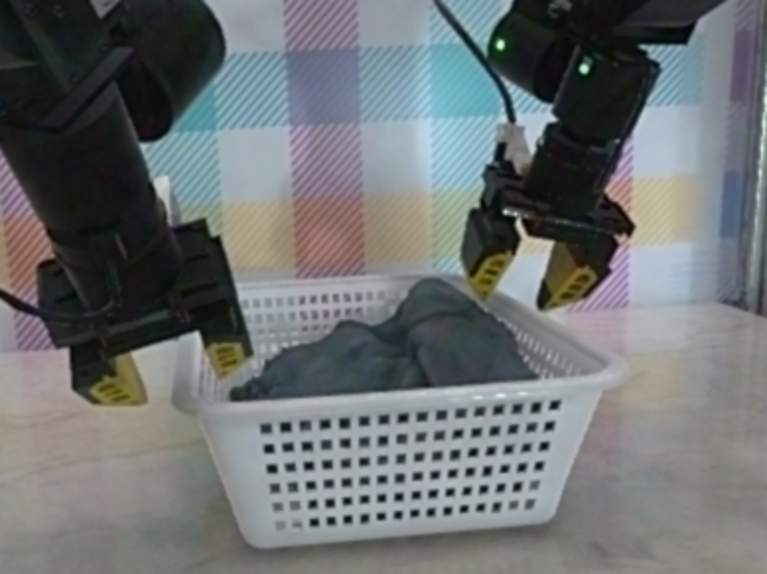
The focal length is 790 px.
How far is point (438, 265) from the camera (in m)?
1.012
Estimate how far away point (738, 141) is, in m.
1.013
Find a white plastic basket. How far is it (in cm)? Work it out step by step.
Pixel: (267, 521)
Endpoints: (199, 419), (601, 392)
Size in pixels = √((601 - 199)² + (419 - 392)²) = 403 px
Physical size ≈ 22.4 cm
Distance from the camera = focal length · physical size / size in pixels = 790 · 22.4 / 403 = 43.9 cm
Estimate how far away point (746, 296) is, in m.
1.025
